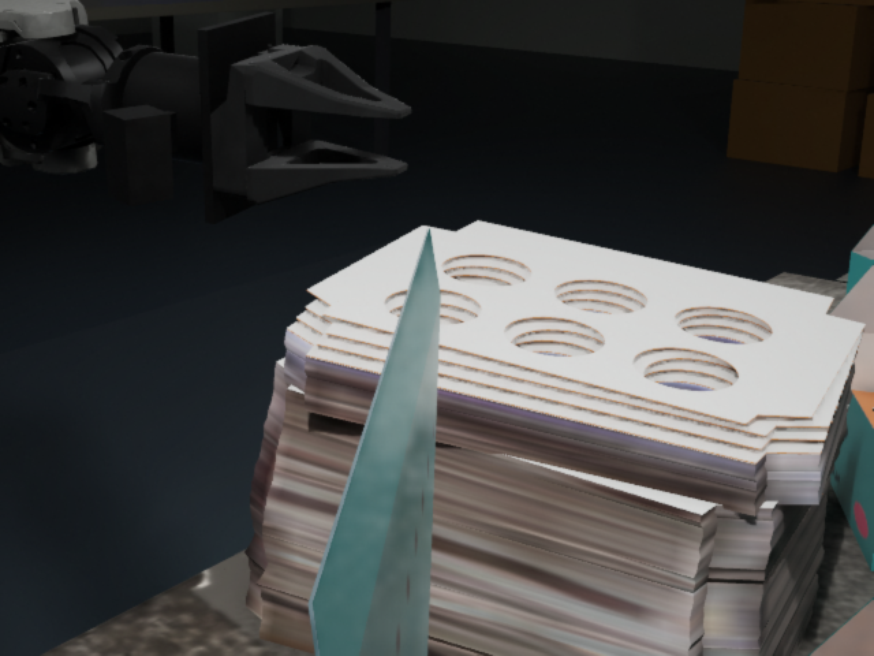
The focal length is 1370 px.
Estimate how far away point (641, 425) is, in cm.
52.6
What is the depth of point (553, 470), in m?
0.530
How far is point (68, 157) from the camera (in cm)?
78.3
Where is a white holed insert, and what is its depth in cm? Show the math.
Position in the image: (794, 364)
Edges: (349, 265), (838, 371)
Apparent size = √((838 - 349)² + (371 - 265)²) = 500 px
Actual size ≈ 22.7 cm
Distance from the camera = focal length · actual size / apparent size = 1370 · 22.7 / 500 = 62.2 cm
